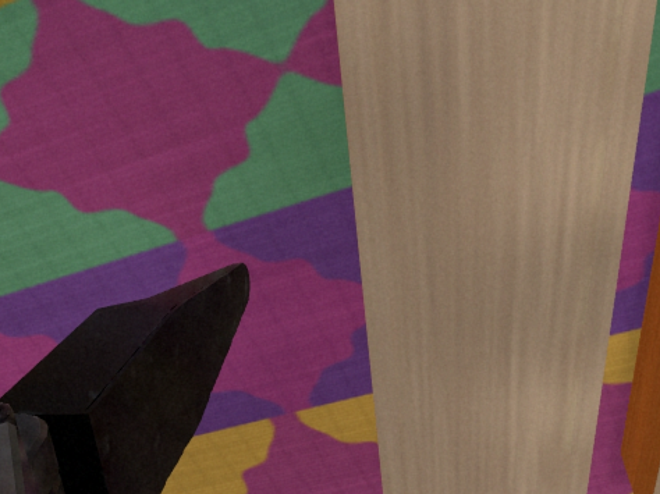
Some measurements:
1. What vertical offset, in the gripper frame, lies between pixel 433,322 and the gripper's approach axis (cm)? Write numbers in words.
down by five centimetres
2. How far forward along the approach axis does pixel 433,322 sit relative to the gripper's fingertips (cm)? Write numbers in words.
six centimetres
3. Where does pixel 428,486 sit relative to the end effector, in its frame, along all three axes (cm)? Write numbers in words.
left by one centimetre, down by twelve centimetres and forward by seven centimetres
4. Left/right offset of pixel 433,322 with respect to the end effector (cm)? Write numbers in words.
left by one centimetre
